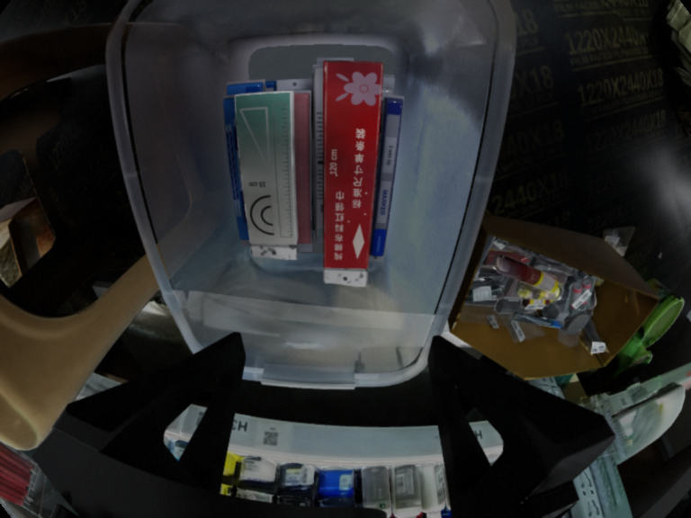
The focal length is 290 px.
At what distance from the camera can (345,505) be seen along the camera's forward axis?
0.293 meters

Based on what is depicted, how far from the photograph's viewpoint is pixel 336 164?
314 mm

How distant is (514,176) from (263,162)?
399 millimetres

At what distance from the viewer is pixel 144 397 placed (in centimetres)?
5.2

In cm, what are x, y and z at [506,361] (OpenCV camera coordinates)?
(28.7, 18.4, 44.4)

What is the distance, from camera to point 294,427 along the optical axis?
360mm

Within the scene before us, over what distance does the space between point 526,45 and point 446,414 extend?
49.2cm

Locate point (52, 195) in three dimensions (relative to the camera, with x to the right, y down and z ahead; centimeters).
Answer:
(-68.2, -14.8, 42.1)

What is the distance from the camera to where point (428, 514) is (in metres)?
0.292

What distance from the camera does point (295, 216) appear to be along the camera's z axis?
1.161ft

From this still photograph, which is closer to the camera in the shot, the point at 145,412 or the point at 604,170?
the point at 145,412

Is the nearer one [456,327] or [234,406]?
[234,406]

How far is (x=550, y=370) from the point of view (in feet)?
1.395

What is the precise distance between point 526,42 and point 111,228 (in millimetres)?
839

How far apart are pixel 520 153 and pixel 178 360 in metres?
0.944

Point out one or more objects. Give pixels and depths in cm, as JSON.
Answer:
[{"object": "blue paint jar", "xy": [325, 478], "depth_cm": 33.0}, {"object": "dark paint jar", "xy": [304, 477], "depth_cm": 32.3}, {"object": "cardboard box", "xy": [623, 312], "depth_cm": 40.1}]

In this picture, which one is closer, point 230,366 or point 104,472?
point 104,472

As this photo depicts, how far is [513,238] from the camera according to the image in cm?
41.2
